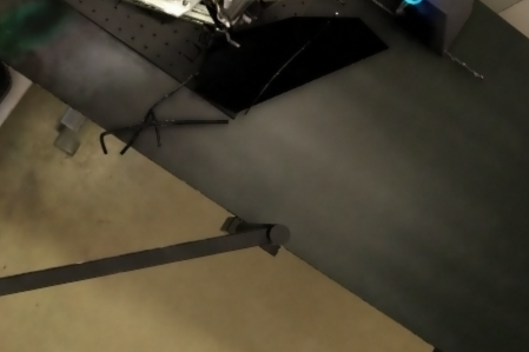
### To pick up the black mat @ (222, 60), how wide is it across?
about 12.0 cm

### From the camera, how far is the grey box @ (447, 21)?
about 85.5 cm

